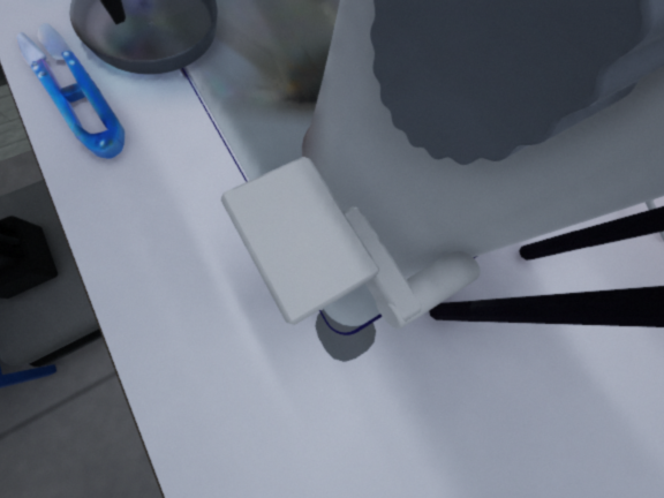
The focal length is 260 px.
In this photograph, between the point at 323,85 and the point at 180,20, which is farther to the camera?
the point at 180,20

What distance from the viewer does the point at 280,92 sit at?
7.12 inches

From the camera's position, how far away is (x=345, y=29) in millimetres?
93

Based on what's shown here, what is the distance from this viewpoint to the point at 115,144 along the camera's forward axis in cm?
13.7

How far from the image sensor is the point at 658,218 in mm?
124

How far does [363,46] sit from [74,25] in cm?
21.0

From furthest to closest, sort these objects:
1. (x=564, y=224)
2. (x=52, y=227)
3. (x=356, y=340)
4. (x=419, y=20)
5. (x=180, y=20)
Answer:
(x=52, y=227)
(x=180, y=20)
(x=356, y=340)
(x=564, y=224)
(x=419, y=20)

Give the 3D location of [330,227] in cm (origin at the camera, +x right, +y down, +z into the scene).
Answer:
(-0.2, -0.7, 8.3)

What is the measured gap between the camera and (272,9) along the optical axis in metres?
0.201

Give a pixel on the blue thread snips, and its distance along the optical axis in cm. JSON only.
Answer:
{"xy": [67, 95], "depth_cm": 13.9}

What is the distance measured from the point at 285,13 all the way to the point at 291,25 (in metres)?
0.014

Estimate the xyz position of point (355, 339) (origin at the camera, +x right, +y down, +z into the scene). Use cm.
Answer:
(1.1, 5.1, 14.8)

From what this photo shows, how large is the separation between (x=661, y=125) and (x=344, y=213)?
0.061m

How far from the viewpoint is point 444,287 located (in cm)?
8.8

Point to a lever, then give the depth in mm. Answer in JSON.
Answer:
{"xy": [315, 270], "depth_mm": 78}

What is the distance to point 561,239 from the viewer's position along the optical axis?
0.158 metres

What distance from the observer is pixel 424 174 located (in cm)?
9.0

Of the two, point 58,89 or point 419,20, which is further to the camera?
point 58,89
